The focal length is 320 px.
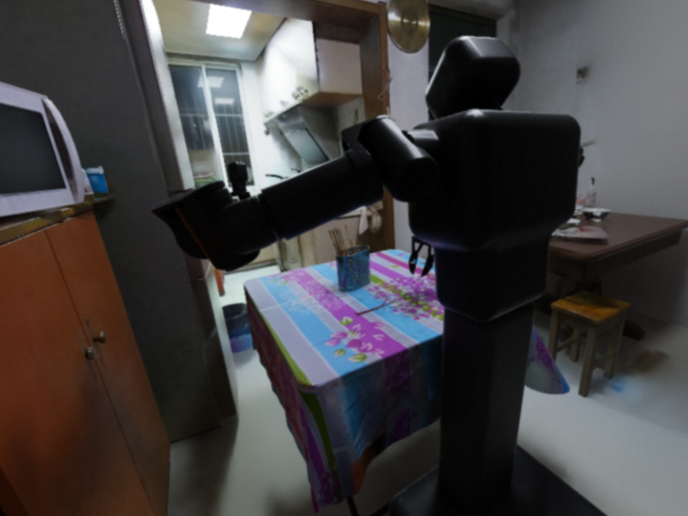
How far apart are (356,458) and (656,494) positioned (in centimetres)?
113.0

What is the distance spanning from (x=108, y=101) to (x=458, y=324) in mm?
1290

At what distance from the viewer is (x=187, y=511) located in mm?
1202

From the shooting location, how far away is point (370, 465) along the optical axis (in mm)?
1250

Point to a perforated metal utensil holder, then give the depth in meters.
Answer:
(357,263), 1.152 meters

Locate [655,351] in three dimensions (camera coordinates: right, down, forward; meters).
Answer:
(1.864, 0.550, 1.638)

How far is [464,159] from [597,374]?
1775 mm

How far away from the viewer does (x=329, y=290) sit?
3.909 feet

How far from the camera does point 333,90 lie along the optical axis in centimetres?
231.3

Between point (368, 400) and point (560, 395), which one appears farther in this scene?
point (560, 395)

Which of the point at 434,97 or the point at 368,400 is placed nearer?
the point at 434,97

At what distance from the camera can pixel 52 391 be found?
25.09 inches

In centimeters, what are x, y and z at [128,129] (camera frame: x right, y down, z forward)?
(-70.2, -43.5, 117.8)

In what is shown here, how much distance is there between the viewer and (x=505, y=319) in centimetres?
60.9

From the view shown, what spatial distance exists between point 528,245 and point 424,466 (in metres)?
1.055

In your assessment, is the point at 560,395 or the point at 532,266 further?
the point at 560,395

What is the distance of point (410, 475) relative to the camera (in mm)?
1180

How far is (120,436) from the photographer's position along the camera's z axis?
2.948 ft
